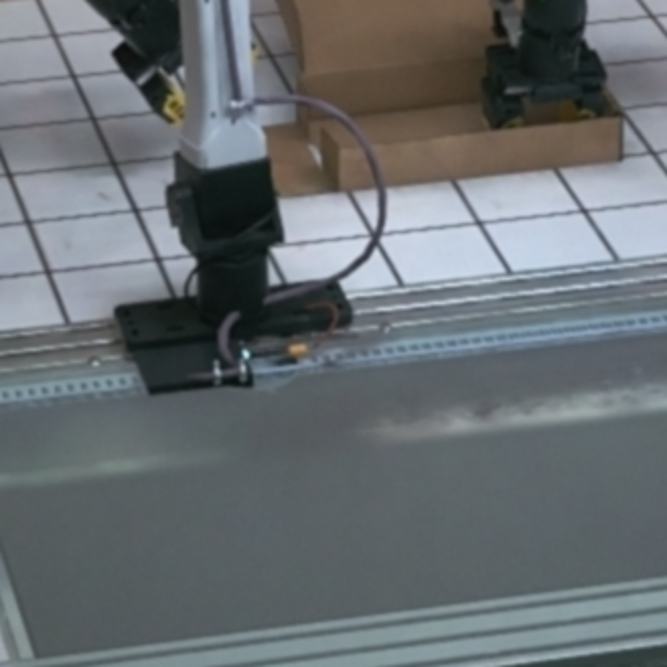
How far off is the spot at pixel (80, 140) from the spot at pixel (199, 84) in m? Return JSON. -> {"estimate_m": 0.45}
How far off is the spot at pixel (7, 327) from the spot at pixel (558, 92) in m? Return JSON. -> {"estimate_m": 0.59}
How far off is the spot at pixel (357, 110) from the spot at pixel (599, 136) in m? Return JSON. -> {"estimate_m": 0.25}
